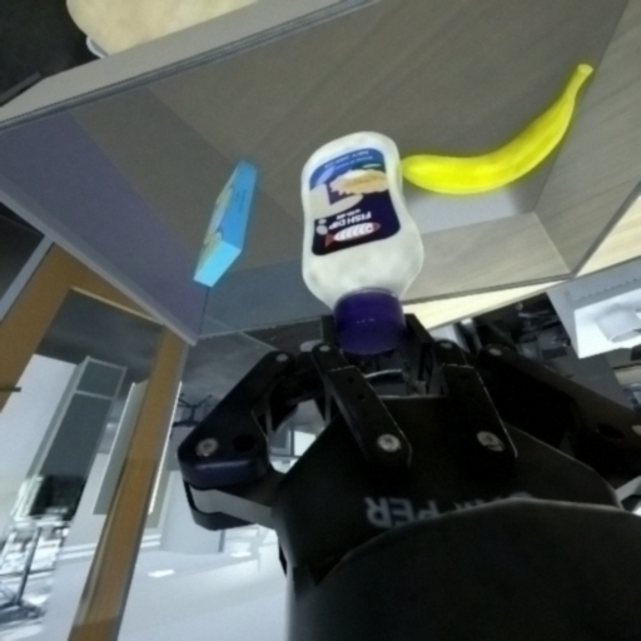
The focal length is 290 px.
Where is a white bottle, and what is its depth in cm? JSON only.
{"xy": [361, 218], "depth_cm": 17.9}
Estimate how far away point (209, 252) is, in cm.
27.3
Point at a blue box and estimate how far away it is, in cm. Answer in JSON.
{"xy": [229, 217], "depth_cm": 26.9}
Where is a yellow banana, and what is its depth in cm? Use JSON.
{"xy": [496, 163], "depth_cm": 30.4}
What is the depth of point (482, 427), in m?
0.077
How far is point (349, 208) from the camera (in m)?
0.188
